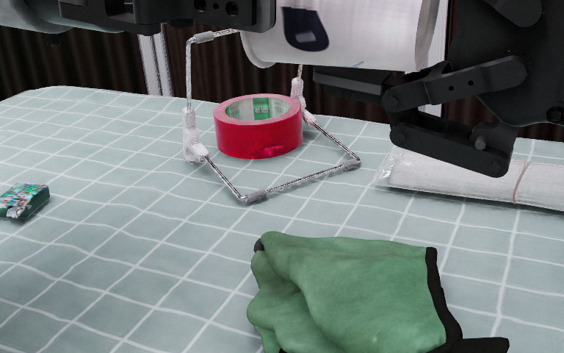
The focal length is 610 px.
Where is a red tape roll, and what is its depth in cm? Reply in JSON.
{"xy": [243, 131], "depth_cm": 67.4}
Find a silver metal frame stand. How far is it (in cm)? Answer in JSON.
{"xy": [201, 154], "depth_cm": 65.1}
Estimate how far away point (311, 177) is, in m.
0.630
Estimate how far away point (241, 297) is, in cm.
47.3
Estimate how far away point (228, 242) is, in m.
0.543
